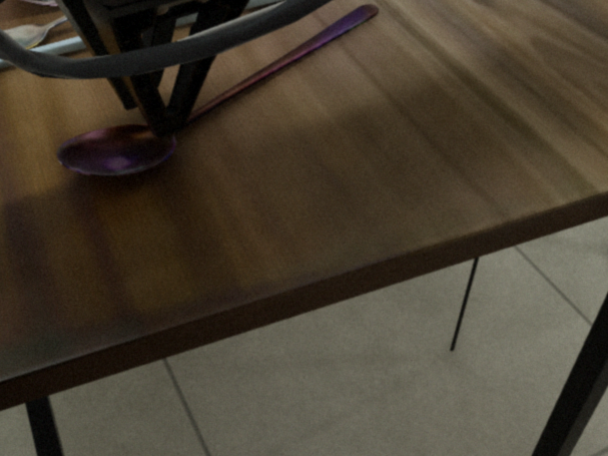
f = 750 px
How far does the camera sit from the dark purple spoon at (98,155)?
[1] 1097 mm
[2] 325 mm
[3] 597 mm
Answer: 2
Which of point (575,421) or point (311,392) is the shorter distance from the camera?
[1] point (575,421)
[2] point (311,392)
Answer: 1
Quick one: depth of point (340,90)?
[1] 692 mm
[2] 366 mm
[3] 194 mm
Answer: 2
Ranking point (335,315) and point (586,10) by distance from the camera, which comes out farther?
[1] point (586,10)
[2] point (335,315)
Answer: 2
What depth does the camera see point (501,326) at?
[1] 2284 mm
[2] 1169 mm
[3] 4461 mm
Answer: 2
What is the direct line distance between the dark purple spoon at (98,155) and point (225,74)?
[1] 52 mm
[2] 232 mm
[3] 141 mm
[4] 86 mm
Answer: 4
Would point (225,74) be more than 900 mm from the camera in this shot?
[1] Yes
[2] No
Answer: 2
